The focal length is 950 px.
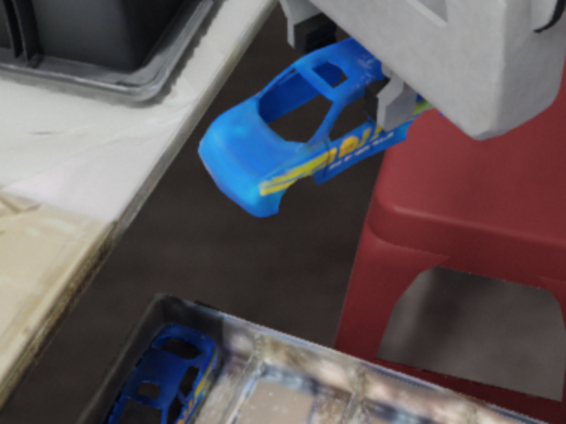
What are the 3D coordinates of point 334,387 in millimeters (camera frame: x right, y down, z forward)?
(37, 127, 688)

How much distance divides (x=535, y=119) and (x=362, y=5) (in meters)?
0.61

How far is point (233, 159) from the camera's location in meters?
0.42

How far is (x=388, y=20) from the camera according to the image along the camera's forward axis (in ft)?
1.15

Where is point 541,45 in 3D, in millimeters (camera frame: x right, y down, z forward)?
(87, -56, 317)

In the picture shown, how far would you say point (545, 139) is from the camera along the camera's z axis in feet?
2.99

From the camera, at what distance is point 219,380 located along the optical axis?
70.2 centimetres

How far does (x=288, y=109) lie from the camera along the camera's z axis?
460 mm

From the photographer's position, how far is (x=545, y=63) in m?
0.32

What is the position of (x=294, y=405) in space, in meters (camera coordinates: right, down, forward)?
(0.008, 0.140, 0.687)

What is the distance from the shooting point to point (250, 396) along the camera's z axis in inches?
27.28

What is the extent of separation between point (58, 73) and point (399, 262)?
44.0 cm

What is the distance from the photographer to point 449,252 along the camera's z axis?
874 millimetres

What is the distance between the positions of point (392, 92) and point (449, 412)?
1.092ft

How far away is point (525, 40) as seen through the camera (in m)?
0.31
